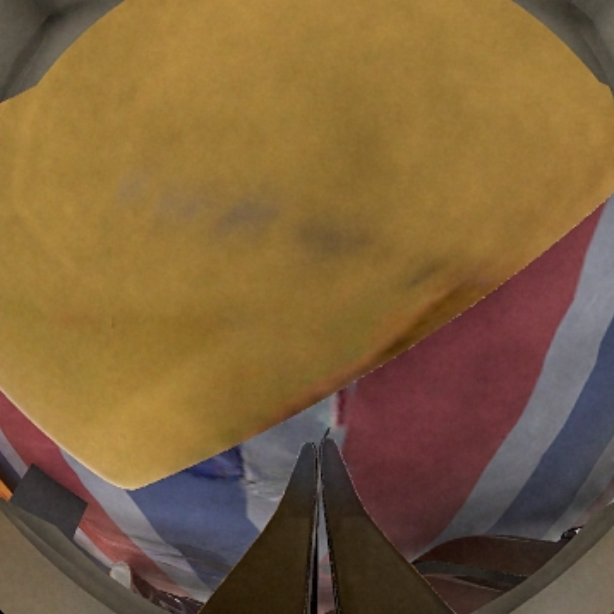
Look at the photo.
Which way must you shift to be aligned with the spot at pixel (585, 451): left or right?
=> Right, as far as I can tell.
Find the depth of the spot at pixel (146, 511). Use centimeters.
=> 14.3 centimetres.
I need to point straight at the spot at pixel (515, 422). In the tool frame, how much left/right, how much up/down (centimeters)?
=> To center the spot at pixel (515, 422) on the tool axis, the gripper moves 8.3 centimetres right and 1.5 centimetres down.
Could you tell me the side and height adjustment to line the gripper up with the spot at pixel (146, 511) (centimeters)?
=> Needs 11.4 centimetres left and 10.3 centimetres down to point at the spot at pixel (146, 511).
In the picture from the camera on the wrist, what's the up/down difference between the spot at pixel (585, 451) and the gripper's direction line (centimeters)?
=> Estimate: 6.4 centimetres down.
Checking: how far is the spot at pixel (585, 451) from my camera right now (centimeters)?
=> 13.9 centimetres, roughly.
